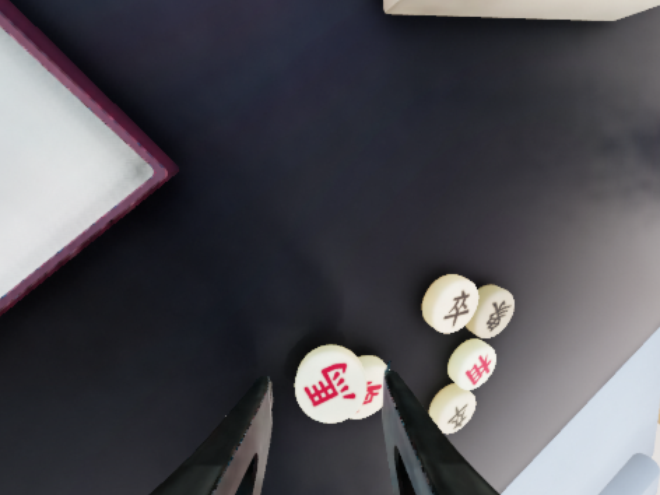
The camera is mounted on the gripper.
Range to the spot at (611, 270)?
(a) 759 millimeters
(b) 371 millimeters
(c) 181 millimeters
c
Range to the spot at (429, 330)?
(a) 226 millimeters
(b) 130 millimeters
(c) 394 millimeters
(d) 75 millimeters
b
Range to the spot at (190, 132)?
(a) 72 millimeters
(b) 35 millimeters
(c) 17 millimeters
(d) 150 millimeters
a
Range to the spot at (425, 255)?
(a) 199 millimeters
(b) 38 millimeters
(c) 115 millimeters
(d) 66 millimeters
c
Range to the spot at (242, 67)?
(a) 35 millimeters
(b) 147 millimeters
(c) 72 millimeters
c
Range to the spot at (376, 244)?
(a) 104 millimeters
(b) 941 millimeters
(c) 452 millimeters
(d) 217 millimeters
a
